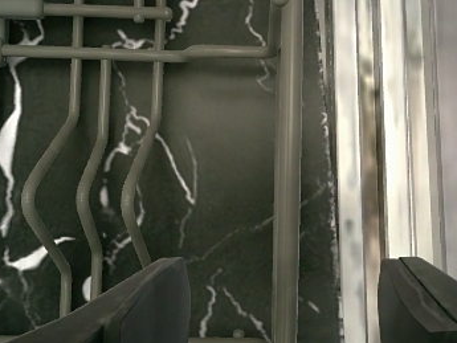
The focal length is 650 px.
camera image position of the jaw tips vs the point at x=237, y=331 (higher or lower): higher
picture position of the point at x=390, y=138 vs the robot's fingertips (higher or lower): higher
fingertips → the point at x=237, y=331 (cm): 12.8
